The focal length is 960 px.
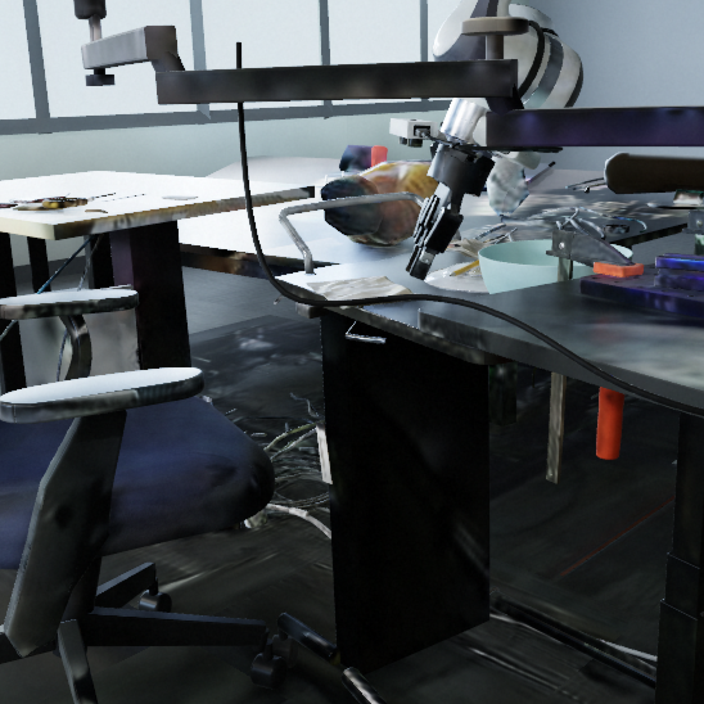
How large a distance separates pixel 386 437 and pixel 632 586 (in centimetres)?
74.6

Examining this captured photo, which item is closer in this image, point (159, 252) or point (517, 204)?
point (159, 252)

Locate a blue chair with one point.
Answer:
(63,510)

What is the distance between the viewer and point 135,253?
2.193m

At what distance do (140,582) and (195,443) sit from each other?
443 mm

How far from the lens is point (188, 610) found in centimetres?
183.5

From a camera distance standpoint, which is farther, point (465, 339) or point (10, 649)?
point (10, 649)

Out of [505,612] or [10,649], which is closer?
[10,649]

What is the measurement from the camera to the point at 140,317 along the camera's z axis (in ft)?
7.309

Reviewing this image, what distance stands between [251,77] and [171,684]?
4.213ft

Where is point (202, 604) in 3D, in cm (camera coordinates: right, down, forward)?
(-28.9, 48.7, 185.6)

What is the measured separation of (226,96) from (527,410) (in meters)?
2.415

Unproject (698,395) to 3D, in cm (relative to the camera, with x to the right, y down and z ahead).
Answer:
(20.7, 2.6, 57.4)

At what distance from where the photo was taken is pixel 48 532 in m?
1.165

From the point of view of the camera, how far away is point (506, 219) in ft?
9.183

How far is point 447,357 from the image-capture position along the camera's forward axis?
1460 mm

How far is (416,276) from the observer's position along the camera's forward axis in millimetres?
1245

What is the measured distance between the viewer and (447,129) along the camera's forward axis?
1.201 m
